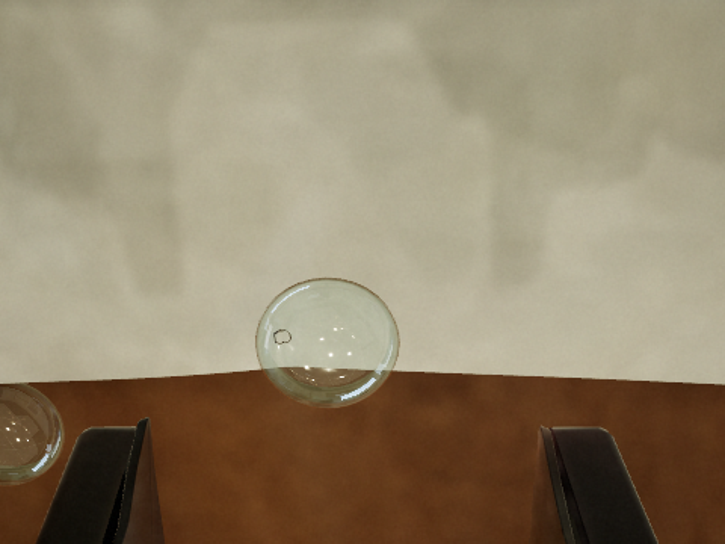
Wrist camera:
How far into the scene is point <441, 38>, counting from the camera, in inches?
Depth: 4.9 in.

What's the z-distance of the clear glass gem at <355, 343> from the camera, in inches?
Close to 5.3 in.

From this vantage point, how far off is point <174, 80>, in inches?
It's roughly 5.0 in from the lens.

